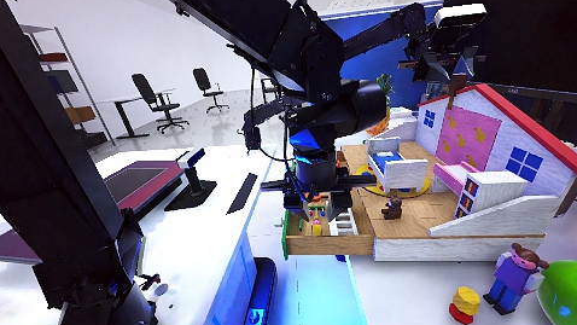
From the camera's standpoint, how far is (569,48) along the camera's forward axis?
1.241 feet

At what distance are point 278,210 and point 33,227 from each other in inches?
57.99

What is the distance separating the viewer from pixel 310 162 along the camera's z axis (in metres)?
0.24

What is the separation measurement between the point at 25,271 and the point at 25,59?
0.46 metres

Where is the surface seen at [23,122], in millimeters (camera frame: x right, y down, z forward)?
(-169, -26, 130)

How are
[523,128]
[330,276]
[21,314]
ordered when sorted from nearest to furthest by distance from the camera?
[523,128]
[21,314]
[330,276]

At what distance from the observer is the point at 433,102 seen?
465 millimetres

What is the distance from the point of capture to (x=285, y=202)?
11.68 inches

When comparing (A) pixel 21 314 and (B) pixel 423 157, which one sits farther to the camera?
(B) pixel 423 157

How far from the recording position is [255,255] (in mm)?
1241

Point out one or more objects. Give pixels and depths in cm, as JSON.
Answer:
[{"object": "teddy", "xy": [395, 208], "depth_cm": 30.8}, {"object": "doll", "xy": [510, 276], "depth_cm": 22.5}, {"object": "cot", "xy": [397, 168], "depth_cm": 33.9}, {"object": "changing table", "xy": [452, 172], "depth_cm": 32.8}, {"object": "lamp", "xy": [462, 295], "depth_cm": 22.9}, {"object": "white toy furniture", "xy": [481, 197], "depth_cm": 26.0}]

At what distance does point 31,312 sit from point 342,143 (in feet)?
2.56

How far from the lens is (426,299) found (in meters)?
0.26

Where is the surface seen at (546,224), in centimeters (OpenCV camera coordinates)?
(32.5, 7.7, 25.8)

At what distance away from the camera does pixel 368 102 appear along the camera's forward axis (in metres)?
0.23

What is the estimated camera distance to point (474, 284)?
0.27 metres

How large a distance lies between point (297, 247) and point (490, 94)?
0.39 meters

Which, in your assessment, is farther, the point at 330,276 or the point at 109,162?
the point at 330,276
